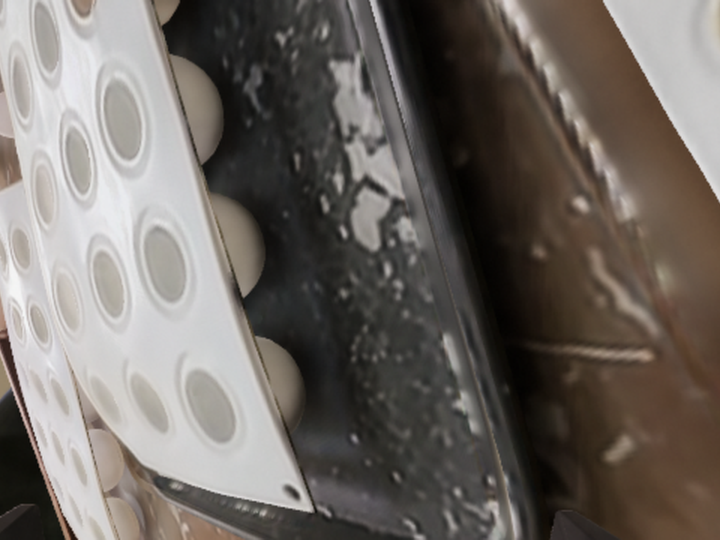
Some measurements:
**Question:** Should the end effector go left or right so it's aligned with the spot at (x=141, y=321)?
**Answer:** left

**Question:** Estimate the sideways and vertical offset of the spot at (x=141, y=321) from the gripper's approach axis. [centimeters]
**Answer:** left: 6.6 cm / down: 2.8 cm

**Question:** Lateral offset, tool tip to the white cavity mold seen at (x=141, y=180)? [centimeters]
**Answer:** left: 5.8 cm

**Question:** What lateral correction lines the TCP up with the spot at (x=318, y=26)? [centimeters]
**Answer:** right: 0.6 cm

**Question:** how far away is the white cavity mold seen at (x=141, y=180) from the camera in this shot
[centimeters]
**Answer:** roughly 22.7 cm

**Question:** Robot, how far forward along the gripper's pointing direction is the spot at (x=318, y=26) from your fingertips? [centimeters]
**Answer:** roughly 12.1 cm

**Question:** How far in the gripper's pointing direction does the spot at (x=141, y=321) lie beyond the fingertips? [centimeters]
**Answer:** roughly 14.7 cm

